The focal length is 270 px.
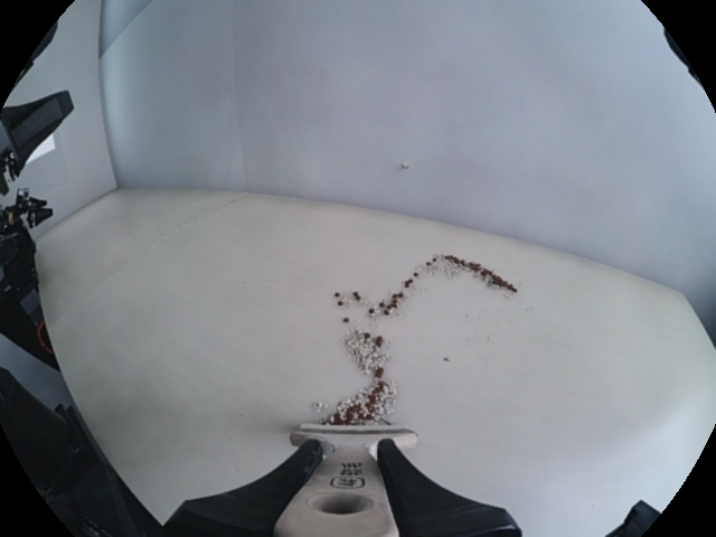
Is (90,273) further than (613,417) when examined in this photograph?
Yes

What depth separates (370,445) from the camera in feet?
0.397

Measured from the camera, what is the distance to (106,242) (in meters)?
0.572

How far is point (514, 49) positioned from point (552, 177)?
0.908 feet

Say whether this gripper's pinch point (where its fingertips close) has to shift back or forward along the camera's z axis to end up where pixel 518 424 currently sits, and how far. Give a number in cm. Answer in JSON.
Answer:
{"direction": "forward", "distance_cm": 12.4}

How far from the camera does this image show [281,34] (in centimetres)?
47.6

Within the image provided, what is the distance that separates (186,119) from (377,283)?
3.012ft

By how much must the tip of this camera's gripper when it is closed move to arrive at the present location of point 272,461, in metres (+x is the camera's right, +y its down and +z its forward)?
(-0.077, 0.102, 0.104)

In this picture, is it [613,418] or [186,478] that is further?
[613,418]

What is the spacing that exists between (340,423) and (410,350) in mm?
125

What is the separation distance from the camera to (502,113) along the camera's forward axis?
422 millimetres

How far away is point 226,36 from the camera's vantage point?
1.680ft

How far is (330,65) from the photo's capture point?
0.495m

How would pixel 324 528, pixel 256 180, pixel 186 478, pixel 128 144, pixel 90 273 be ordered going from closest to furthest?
pixel 324 528
pixel 186 478
pixel 90 273
pixel 256 180
pixel 128 144

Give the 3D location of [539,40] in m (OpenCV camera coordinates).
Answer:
(0.352, -0.440, 0.299)

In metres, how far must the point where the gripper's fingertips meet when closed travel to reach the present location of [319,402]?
0.174

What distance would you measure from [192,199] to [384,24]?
2.588ft

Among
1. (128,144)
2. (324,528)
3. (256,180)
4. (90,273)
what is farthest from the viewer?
(128,144)

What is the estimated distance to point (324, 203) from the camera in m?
0.708

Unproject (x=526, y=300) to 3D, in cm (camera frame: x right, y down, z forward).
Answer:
(27.7, 5.2, 38.1)

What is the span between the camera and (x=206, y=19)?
1.597 feet

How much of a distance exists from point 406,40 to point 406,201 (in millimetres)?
376

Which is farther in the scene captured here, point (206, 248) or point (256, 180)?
point (256, 180)

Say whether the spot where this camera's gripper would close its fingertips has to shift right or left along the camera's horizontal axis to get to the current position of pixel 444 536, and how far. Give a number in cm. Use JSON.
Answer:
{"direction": "right", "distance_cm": 1.9}

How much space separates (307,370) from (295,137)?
1.916 ft

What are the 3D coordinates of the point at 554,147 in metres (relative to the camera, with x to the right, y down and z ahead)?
(0.401, -0.248, 0.408)

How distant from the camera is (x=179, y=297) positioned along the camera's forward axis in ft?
1.265
